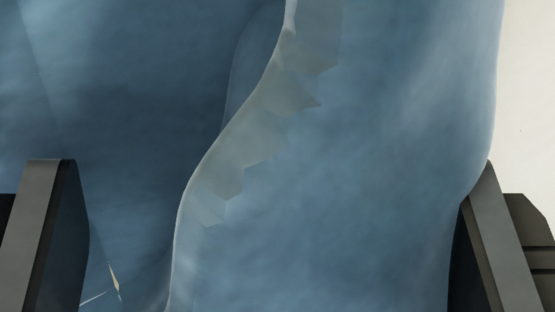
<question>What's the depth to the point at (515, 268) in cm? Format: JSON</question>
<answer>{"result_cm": 10.4}</answer>
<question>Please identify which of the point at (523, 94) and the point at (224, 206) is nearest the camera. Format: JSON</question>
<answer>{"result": "point at (224, 206)"}</answer>
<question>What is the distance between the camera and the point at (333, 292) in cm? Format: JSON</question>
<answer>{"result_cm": 10.3}</answer>
